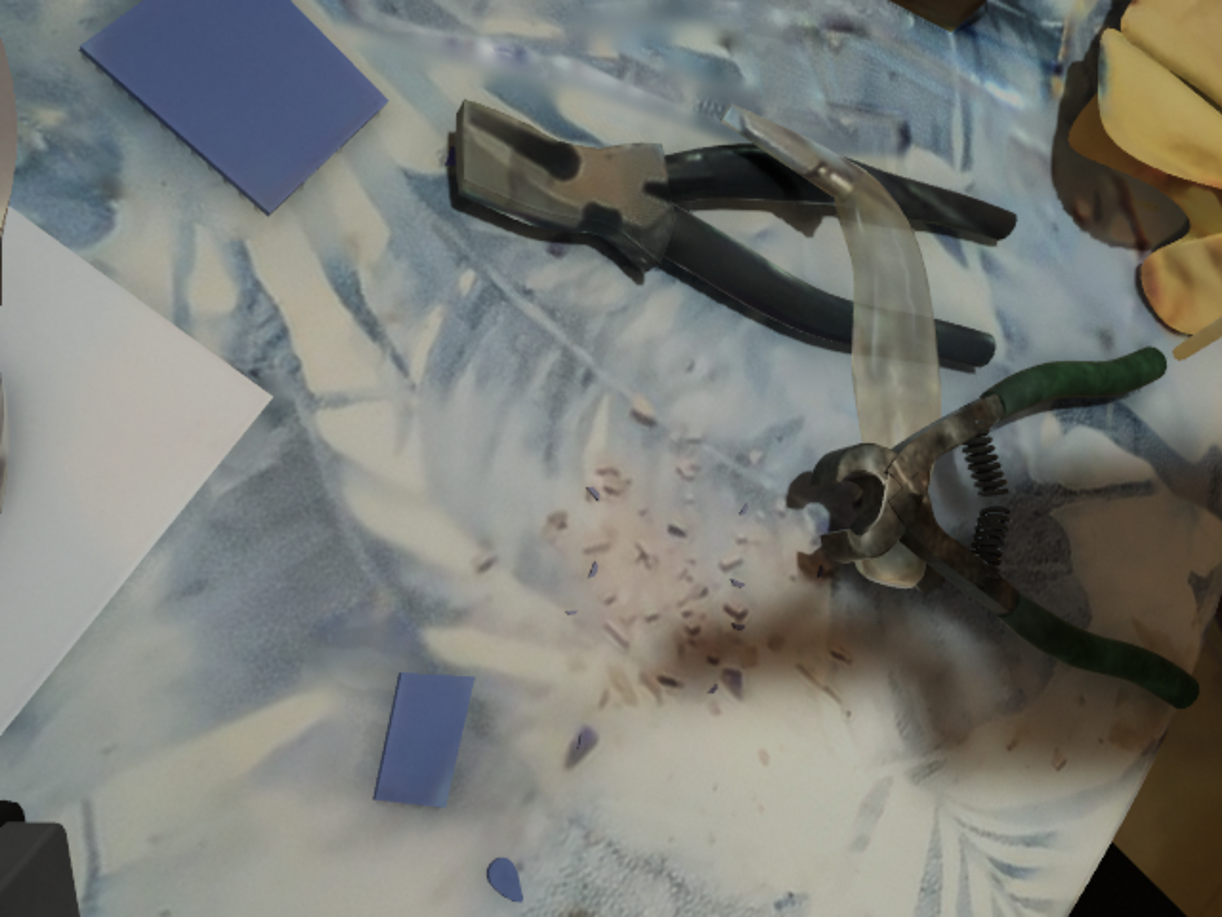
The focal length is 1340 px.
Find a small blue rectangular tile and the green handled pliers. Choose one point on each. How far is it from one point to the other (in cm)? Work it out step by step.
Small blue rectangular tile: pixel (430, 709), depth: about 36.7 cm
Green handled pliers: pixel (892, 512), depth: about 41.2 cm
Difference across the image: about 14.2 cm
Depth difference = 41.2 - 36.7 = 4.5 cm
Total distance = sqrt(difference across the image^2 + depth difference^2) = sqrt(14.2^2 + 4.5^2) = 14.9 cm
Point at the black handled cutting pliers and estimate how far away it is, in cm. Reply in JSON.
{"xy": [594, 188], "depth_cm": 40.5}
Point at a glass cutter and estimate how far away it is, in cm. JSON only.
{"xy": [905, 398], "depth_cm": 43.8}
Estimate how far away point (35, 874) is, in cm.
7.4
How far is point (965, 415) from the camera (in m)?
0.441
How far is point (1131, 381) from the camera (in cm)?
50.3
